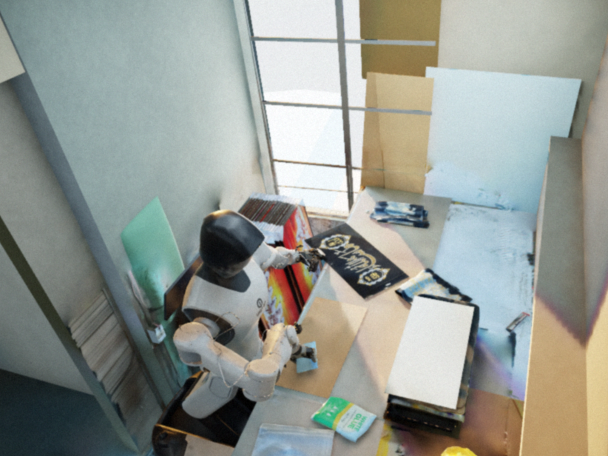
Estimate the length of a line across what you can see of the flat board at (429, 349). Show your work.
Actual size ≈ 27.1 cm
Endpoints: (399, 343), (465, 358)
Size in pixels = √((465 − 399)² + (358 − 343)²) = 68 px
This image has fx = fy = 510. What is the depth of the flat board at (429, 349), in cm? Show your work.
Depth = focal length × actual size / size in pixels = 510 × 27.1 / 68 = 203.2 cm
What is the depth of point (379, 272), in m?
2.680
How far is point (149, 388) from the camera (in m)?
2.727
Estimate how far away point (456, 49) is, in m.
2.684
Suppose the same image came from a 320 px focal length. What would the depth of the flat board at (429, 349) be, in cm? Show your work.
Depth = focal length × actual size / size in pixels = 320 × 27.1 / 68 = 127.5 cm
